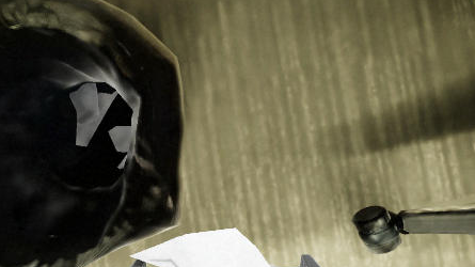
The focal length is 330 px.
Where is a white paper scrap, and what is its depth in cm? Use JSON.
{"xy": [84, 107], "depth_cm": 46.0}
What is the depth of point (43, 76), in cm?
38.6
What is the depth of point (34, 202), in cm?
36.8
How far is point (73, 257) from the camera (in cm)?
27.7
